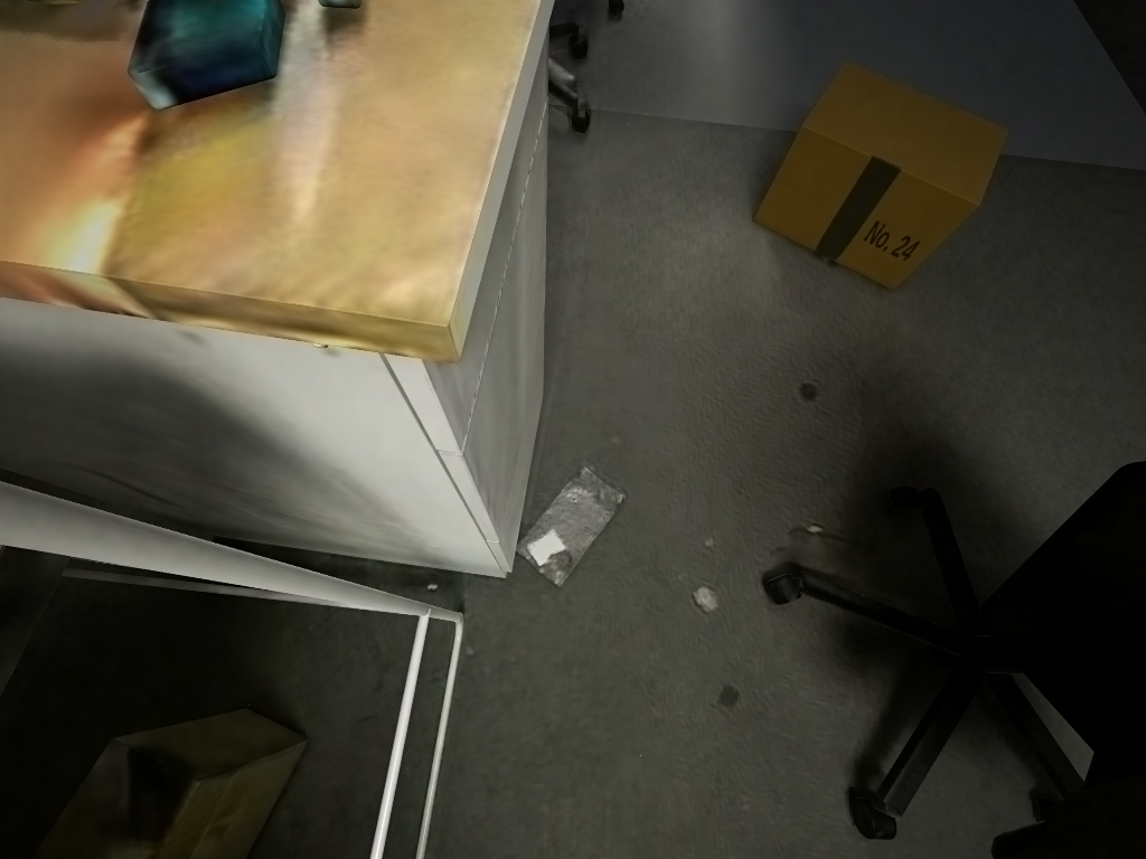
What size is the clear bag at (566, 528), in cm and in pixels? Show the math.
Actual size: about 24.1 cm
Opposite edges: (535, 569), (603, 482)
Size in pixels = sqrt((603 - 535)^2 + (569 - 482)^2) = 110 px
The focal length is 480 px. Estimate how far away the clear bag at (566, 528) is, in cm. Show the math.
Distance = focal length * actual size / size in pixels = 480 * 24.1 / 110 = 105.2 cm
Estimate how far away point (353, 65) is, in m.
0.222
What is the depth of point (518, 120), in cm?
24.2
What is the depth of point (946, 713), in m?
0.847
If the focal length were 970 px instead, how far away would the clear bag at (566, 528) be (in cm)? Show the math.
Distance = focal length * actual size / size in pixels = 970 * 24.1 / 110 = 212.5 cm
